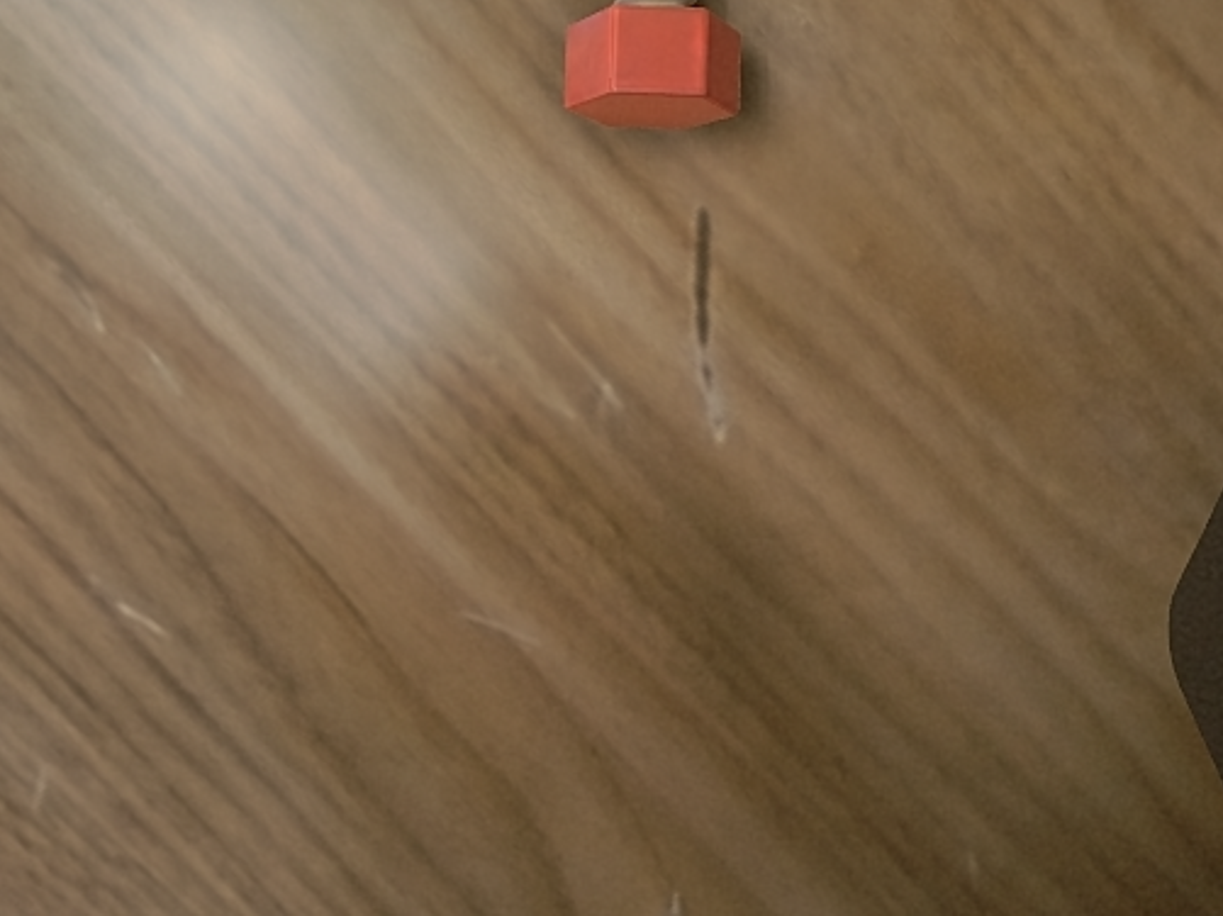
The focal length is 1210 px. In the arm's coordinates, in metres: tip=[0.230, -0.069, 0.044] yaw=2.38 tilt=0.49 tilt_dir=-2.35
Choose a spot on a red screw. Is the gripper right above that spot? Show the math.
Red screw: pixel (629, 62)
Spot straight below the gripper: (568, 270)
Gap right in the image ≈ 0.008 m
Gap up in the image ≈ 0.031 m
Image right, in the arm's axes = (cos(yaw), sin(yaw)) = (cos(2.38), sin(2.38)) = (-0.724, 0.690)
Image up, in the arm's axes = (-sin(yaw), cos(yaw)) = (-0.690, -0.724)
Move = gap right * image right + gap up * image up = 0.008 * (-0.724, 0.690) + 0.031 * (-0.690, -0.724) = (-0.027, -0.017) m
Target = tip + move = (0.230, -0.069) + (-0.027, -0.017) = (0.203, -0.086) m
Length of the move = sqrt((-0.027)^2 + (-0.017)^2) = 0.032 m
Lined up (within 0.02 m)? 0.032 >= 0.02, so no
